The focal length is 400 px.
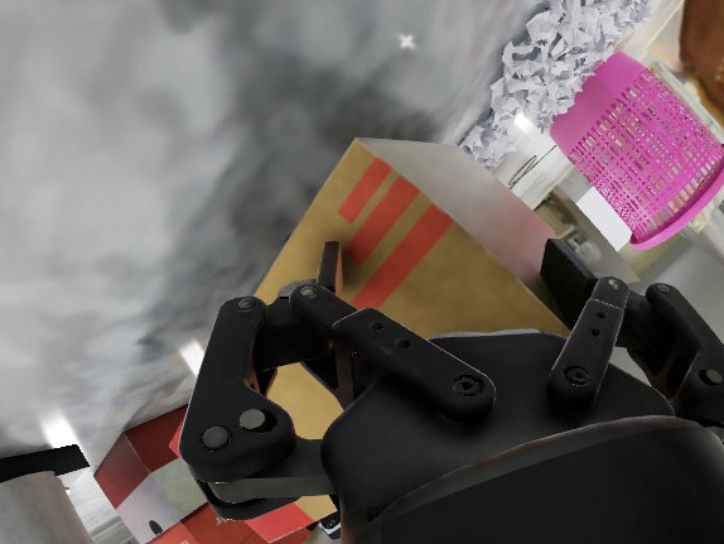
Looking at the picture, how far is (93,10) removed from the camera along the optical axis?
7.3cm

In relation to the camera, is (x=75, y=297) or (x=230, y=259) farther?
(x=230, y=259)

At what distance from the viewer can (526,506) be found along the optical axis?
0.115ft

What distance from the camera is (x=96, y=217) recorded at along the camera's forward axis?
13.4cm

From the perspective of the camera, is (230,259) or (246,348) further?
(230,259)

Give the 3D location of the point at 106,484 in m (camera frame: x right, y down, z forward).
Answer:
(-0.323, 0.270, 0.382)

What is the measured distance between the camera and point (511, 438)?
2.74 inches

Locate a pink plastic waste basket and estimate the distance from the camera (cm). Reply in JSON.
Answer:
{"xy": [594, 96], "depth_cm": 60.2}

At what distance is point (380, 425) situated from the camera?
0.245 feet

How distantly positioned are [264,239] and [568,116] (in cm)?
67.2

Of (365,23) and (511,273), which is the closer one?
(511,273)

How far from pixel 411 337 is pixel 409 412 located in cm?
1.8

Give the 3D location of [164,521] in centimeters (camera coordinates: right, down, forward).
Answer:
(-21.8, 27.8, 34.4)

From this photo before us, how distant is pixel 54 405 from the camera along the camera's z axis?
8.22 inches

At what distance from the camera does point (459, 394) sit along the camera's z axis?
73 millimetres

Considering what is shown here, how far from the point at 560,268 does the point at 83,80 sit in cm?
17.7

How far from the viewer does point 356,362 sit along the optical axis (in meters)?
0.098

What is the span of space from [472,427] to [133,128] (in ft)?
0.450
